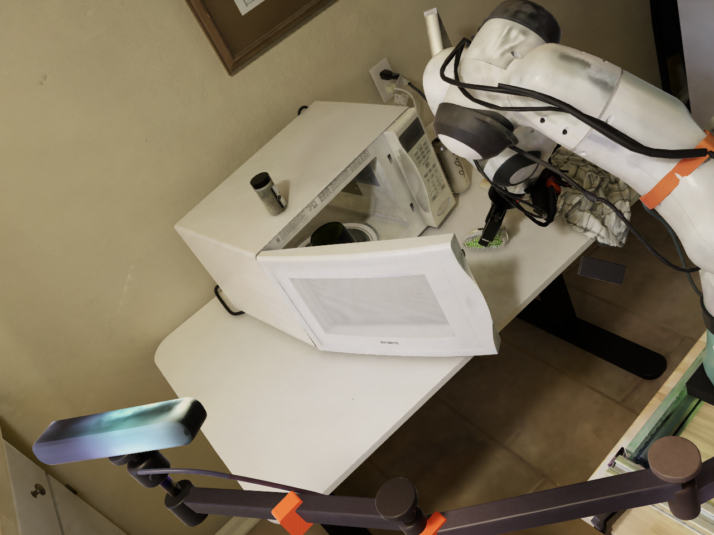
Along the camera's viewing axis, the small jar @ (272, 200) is 1.38 m out.
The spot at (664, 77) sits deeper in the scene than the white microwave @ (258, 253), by 1.25 m.
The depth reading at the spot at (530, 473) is 1.89 m.
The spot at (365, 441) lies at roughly 1.26 m from the camera.
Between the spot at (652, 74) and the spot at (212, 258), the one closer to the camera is the spot at (212, 258).
